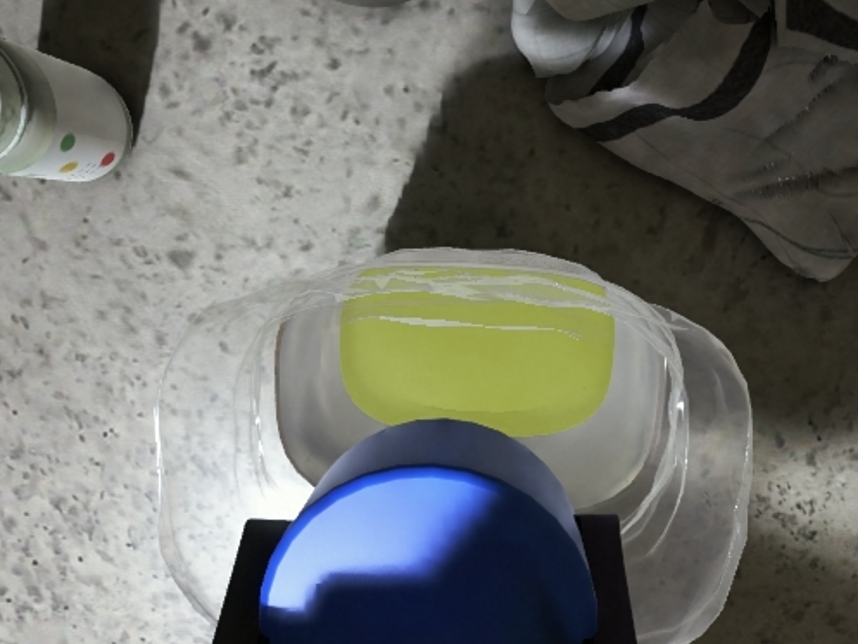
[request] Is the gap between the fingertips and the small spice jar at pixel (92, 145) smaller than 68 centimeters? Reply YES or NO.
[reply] YES
